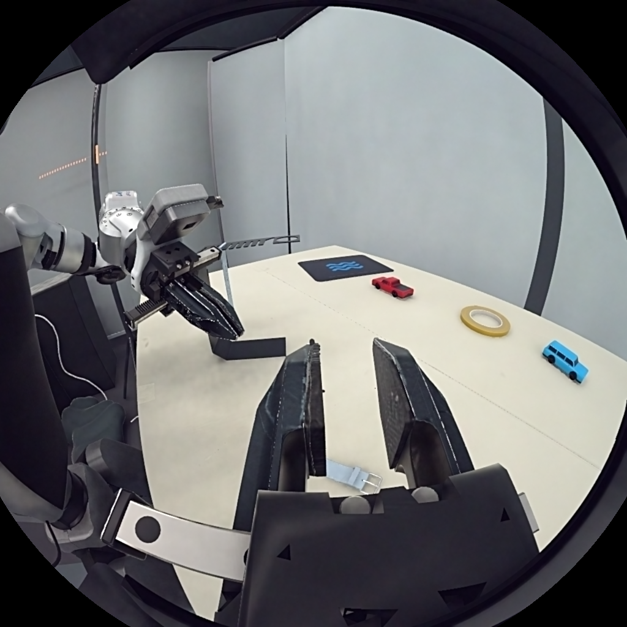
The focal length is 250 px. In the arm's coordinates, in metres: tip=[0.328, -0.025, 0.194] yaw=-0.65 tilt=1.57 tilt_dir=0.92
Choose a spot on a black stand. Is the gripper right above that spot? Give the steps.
Black stand: pixel (277, 346)
Spot straight below the gripper: (334, 497)
Offset right in the image ≈ -0.085 m
Offset up in the image ≈ 0.247 m
Image right, in the arm's axes = (cos(yaw), sin(yaw)) = (cos(-0.65), sin(-0.65)) = (0.796, -0.605)
Image up, in the arm's axes = (-sin(yaw), cos(yaw)) = (0.605, 0.796)
Move = offset right · image right + offset up · image up = -0.085 · (0.796, -0.605) + 0.247 · (0.605, 0.796) = (0.082, 0.248) m
New position = tip + move = (0.328, -0.025) + (0.082, 0.248) = (0.410, 0.223) m
Length of the move = √(0.082² + 0.248²) = 0.261 m
Lined up (within 0.02 m)? 0.261 ≥ 0.02, so no
